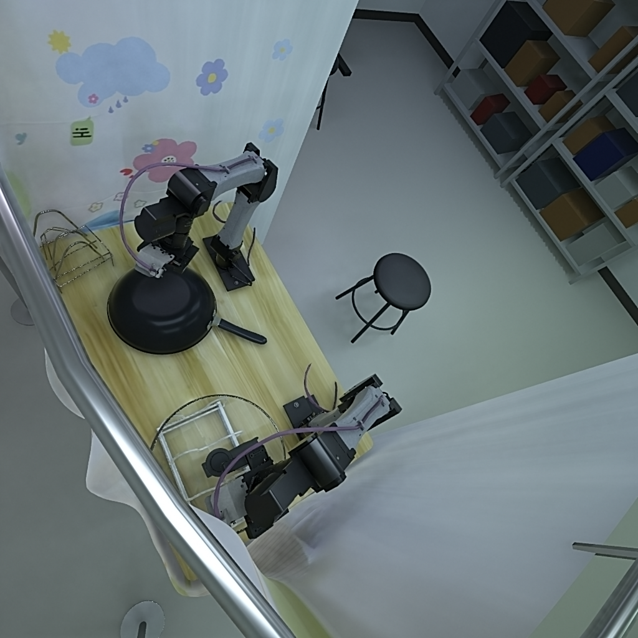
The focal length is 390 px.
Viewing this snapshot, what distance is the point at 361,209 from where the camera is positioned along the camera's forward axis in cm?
271.4

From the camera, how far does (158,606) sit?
1478mm

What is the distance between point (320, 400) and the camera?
125.2 centimetres

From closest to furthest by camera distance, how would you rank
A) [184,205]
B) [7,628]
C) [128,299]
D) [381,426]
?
[184,205]
[128,299]
[7,628]
[381,426]

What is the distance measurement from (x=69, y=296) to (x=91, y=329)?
0.117m

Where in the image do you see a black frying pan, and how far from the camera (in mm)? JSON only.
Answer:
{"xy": [140, 314], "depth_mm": 1077}

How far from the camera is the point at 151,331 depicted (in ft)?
3.548

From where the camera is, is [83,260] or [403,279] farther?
[403,279]

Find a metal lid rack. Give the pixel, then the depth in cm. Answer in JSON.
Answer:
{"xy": [83, 236], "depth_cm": 108.2}

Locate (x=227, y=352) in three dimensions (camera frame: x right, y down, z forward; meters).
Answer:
(-0.284, 0.103, 1.209)

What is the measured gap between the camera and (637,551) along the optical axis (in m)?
0.288

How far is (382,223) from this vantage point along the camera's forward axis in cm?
273.2

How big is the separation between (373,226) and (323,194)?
1.335 feet

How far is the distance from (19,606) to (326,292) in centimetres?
185.6

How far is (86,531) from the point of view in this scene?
1.502 m

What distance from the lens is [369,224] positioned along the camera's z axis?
2.683 meters

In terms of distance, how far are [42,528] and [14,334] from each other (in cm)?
79.9

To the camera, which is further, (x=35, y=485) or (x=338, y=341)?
(x=338, y=341)

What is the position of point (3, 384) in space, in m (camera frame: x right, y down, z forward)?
(-1.287, 0.266, 1.598)
